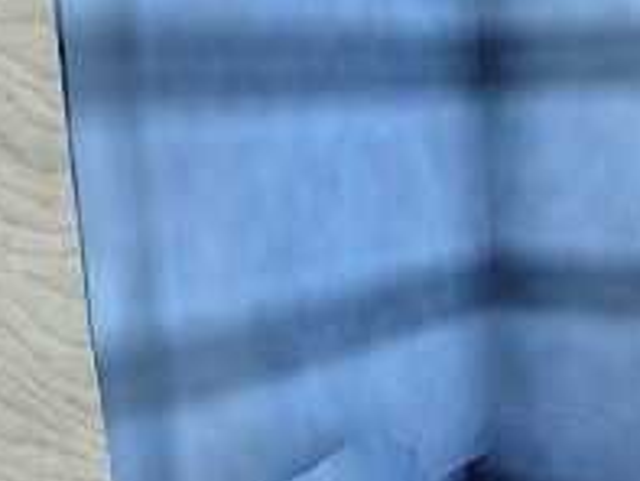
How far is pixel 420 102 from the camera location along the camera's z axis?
7.87 inches

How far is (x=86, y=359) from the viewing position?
0.294 metres

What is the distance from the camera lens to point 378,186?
0.190 metres

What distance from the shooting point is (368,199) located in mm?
187

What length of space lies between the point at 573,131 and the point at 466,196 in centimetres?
1.5

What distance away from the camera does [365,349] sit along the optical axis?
18.4 centimetres

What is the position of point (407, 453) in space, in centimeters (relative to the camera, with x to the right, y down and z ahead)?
(0.9, 2.2, 19.1)

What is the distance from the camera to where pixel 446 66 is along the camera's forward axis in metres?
0.206

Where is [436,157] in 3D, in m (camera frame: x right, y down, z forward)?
(0.013, -0.009, 0.203)

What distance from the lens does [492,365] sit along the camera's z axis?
21.5 cm

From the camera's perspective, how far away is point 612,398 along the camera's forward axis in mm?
204

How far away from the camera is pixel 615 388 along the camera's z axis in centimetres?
20.3

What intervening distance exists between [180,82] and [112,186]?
0.013 m

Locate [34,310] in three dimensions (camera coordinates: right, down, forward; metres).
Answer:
(-0.048, 0.012, 0.305)
